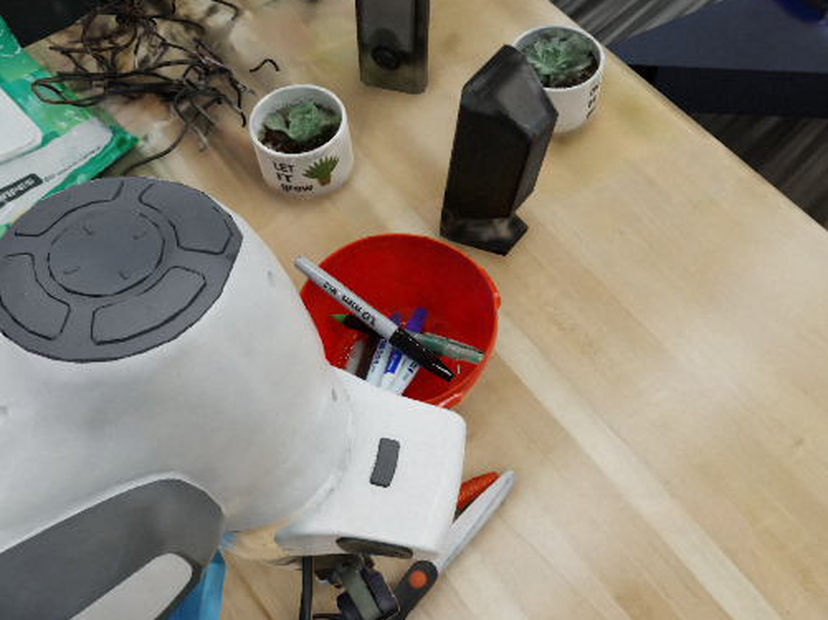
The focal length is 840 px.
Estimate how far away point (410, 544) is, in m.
0.338
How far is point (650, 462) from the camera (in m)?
0.587
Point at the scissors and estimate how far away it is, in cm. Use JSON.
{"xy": [425, 569], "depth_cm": 54.3}
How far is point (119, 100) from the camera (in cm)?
78.6
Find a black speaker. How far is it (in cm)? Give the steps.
Location: (399, 23)
Edges: (357, 21), (429, 21)
Size in the image = 429 - 357 = 72 px
Real size ≈ 6.5 cm
Depth = focal length × real size / size in the image = 840 × 6.5 / 72 = 75.8 cm
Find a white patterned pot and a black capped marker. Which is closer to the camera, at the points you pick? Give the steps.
White patterned pot: pixel (288, 146), depth ≈ 69.7 cm
Black capped marker: pixel (357, 303), depth ≈ 56.5 cm
Depths: 56.5 < 69.7
Closer: black capped marker
